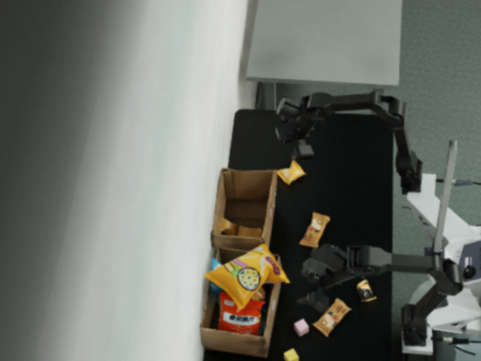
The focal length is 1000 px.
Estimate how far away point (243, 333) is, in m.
3.097
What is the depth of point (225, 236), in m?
3.220
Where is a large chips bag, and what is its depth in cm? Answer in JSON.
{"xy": [249, 275], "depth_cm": 306.8}
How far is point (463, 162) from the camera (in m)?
4.454
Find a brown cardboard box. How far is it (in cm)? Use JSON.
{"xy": [249, 188], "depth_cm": 344.4}
